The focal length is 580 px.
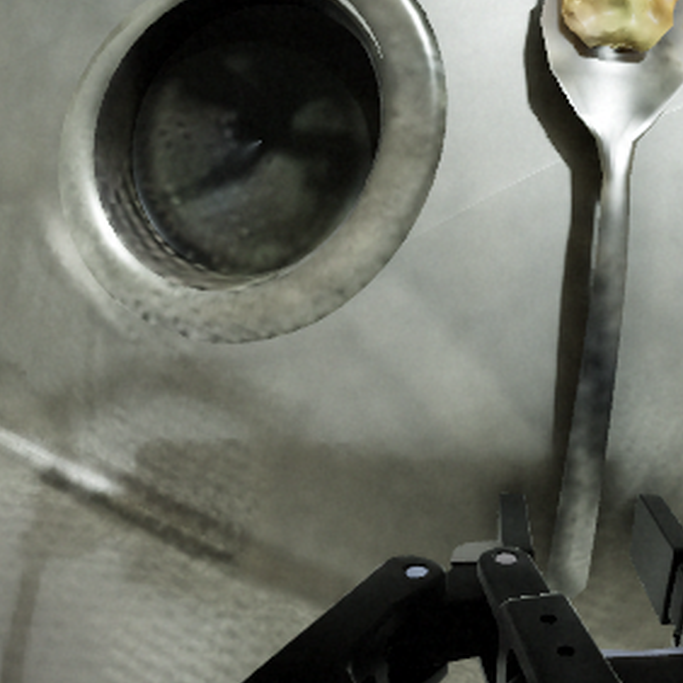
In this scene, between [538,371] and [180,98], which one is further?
[180,98]

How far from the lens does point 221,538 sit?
0.18 metres

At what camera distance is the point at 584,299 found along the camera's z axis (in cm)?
13.8

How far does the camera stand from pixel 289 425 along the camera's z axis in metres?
0.17

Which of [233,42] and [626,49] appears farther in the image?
[233,42]

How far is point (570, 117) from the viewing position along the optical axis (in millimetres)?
128

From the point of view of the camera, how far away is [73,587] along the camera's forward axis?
0.14 metres

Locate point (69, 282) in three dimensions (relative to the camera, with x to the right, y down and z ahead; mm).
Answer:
(-84, -21, 168)

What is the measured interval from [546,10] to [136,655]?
18.0 cm

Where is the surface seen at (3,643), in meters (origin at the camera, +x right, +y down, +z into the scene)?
(-0.089, 0.066, 0.117)

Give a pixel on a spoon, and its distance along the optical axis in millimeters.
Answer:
[626, 42], 109 millimeters

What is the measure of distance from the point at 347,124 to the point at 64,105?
0.09 meters

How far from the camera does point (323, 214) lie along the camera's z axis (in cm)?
17.2

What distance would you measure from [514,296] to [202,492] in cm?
10.9

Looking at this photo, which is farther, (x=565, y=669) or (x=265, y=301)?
(x=265, y=301)

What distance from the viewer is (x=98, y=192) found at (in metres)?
0.17

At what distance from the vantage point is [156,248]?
0.18 m
